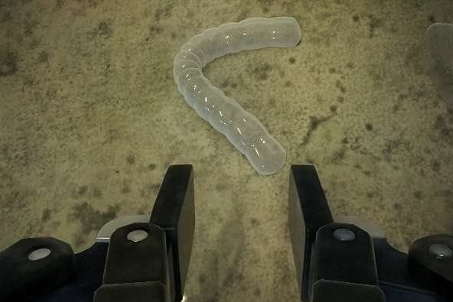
how far forward along the gripper's axis is the point at (x=325, y=70) relative to the finger tips
Use metres.

Still 0.090 m.

Sideways move to line up with the dental retainer at (x=444, y=66), please. Use metres.

About 0.088 m right, I think.

Compute the distance from the fingertips to the clear dental tray at (x=188, y=85). Use metres.

It's 0.075 m.

Work out how far the dental retainer at (x=444, y=66) is from the camera's viewpoint. Use metres.

Around 0.219 m.

What's the fingertip-to-target distance if the target is the point at (x=159, y=105)? Use metres.

0.087 m away.

Please state the horizontal and vertical adjustment that aligns the gripper's axis with the point at (x=325, y=70). Use metres.

Slide 0.038 m right and 0.017 m up.

